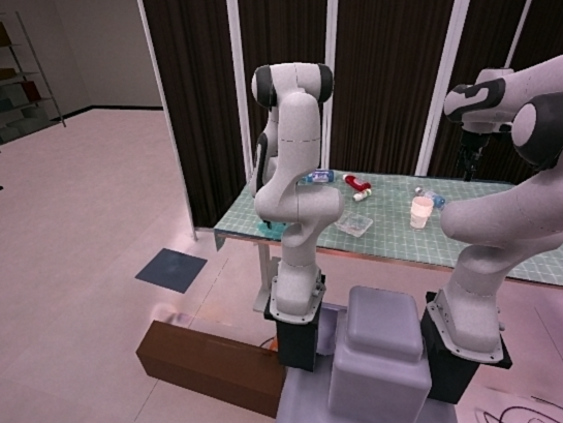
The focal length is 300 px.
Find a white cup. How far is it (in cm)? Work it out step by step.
Position in the image: (417, 220)
Edge pixels: (414, 229), (425, 197)
Size in the image = √((425 - 414)² + (229 - 197)²) = 34 px
Actual size ≈ 14.3 cm
Distance from the camera = focal length · actual size / size in the image = 300 · 14.3 / 34 = 126.2 cm
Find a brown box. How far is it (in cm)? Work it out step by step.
Position in the image: (204, 365)
Edge pixels: (202, 393), (222, 337)
Size in the image = √((222 - 202)² + (393 - 337)²) = 59 px
Actual size ≈ 27.4 cm
Distance from the camera = focal length · actual size / size in the image = 300 · 27.4 / 59 = 139.3 cm
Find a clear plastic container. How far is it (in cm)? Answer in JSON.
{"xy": [358, 221], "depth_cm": 130.6}
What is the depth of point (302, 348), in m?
1.10
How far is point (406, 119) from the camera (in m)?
1.79
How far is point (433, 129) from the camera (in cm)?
174.4
